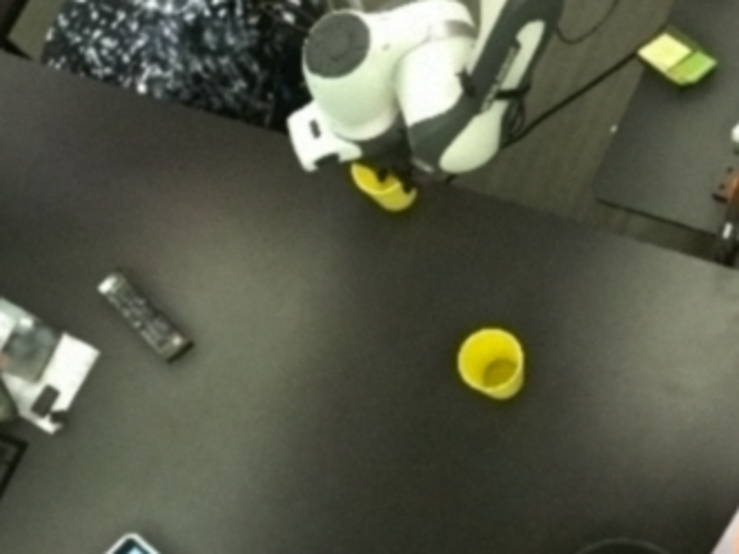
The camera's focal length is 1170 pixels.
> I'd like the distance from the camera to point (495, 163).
8.0 ft
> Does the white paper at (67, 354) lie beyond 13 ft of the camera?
no
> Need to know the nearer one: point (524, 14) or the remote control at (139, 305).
point (524, 14)
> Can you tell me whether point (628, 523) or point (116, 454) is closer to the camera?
point (628, 523)
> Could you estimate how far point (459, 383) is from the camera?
4.9 ft
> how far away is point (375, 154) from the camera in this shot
4.3 ft
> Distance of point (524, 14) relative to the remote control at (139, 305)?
2.7 ft
